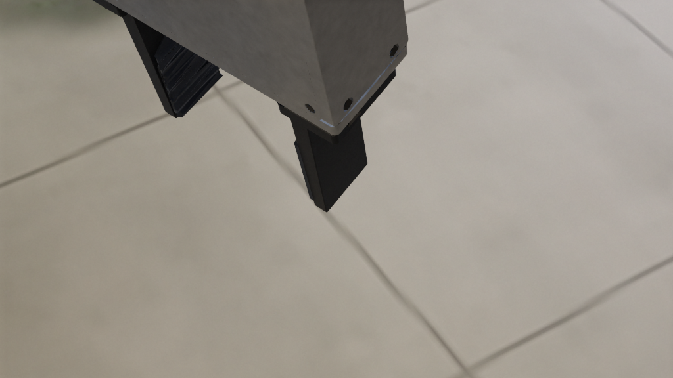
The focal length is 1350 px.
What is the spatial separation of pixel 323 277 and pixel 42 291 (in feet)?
0.846

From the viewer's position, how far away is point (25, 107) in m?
1.413

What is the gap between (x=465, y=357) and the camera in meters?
1.183

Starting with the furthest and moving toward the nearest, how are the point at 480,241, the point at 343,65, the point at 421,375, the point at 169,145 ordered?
the point at 169,145 > the point at 480,241 > the point at 421,375 > the point at 343,65

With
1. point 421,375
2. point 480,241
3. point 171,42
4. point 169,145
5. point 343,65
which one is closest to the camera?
point 343,65

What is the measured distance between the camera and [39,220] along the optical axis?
1303 mm

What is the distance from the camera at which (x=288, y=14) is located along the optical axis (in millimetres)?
417

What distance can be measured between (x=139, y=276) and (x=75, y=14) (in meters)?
0.398

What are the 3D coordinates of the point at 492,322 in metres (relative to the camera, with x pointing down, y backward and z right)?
(0.119, -1.209, 0.139)

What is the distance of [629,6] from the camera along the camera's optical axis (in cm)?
150.8

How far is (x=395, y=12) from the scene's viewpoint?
458mm

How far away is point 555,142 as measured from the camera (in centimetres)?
136.4

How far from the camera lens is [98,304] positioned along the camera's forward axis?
4.040ft

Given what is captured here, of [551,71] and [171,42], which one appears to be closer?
[171,42]

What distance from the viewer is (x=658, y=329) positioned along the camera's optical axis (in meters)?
1.200

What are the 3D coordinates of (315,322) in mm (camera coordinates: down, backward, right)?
(120, -1213, -19)

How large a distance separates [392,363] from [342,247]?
140 millimetres

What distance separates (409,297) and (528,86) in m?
0.312

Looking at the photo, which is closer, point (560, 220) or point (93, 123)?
point (560, 220)

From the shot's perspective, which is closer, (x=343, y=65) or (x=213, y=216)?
(x=343, y=65)

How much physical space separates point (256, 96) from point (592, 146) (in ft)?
1.147

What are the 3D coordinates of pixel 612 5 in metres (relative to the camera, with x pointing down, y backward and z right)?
(-0.205, -1.510, 0.308)

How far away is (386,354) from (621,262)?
0.243 meters
